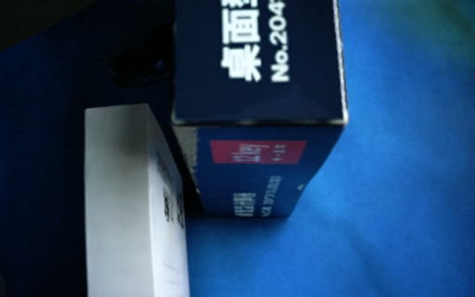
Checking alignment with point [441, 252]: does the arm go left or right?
right

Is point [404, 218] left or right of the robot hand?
right

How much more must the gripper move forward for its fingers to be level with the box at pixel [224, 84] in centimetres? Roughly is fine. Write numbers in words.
five centimetres

